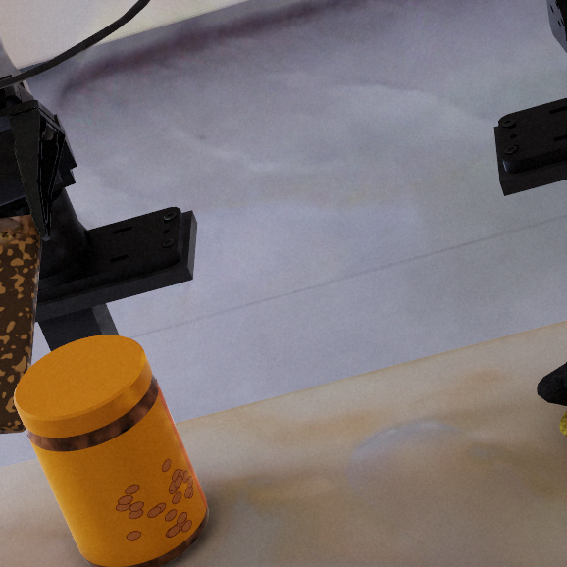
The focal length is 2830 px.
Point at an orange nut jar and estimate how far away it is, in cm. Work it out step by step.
Pixel: (157, 494)
Edges: (61, 510), (188, 456)
Span in pixels = √((188 − 61)² + (510 − 456)²) = 138 px
Real span ≈ 7.5 cm
Distance = focal length × real span / span in pixels = 2830 × 7.5 / 138 = 153.8 cm
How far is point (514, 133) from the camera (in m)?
2.000
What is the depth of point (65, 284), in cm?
205.6
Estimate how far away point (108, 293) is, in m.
2.051
